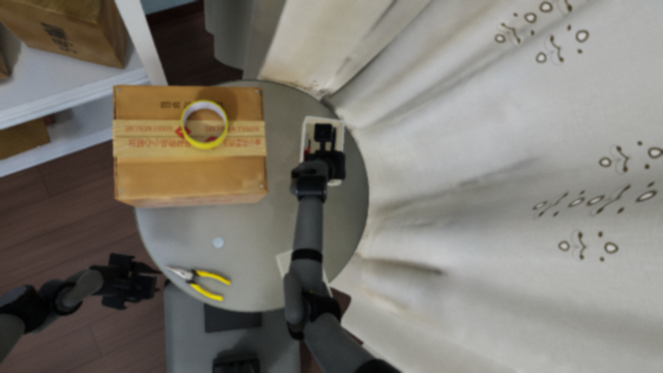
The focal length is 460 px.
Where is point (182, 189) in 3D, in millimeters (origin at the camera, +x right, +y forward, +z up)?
(-284, 870, -5)

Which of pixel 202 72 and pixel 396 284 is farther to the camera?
pixel 202 72

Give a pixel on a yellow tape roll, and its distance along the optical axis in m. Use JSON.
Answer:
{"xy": [194, 105], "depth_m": 0.855}

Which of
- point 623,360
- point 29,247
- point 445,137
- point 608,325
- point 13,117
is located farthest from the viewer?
point 29,247

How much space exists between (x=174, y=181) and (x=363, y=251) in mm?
520

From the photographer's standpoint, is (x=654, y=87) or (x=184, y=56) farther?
(x=184, y=56)

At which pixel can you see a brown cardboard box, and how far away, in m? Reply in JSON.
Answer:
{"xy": [147, 145], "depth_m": 0.862}

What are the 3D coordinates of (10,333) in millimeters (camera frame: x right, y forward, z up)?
(-486, 691, -222)

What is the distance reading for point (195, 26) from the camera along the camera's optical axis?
1913mm

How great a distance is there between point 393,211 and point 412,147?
0.23 metres

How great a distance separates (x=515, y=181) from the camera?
659mm

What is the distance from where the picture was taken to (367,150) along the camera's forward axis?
1208mm

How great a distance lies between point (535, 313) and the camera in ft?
1.79

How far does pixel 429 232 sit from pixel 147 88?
0.59m

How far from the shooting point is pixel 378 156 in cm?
112.2

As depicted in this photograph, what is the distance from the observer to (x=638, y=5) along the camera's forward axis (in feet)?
1.24

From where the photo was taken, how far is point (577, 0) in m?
0.46

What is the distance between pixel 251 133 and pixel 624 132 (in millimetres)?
644

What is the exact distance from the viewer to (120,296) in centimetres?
86.4
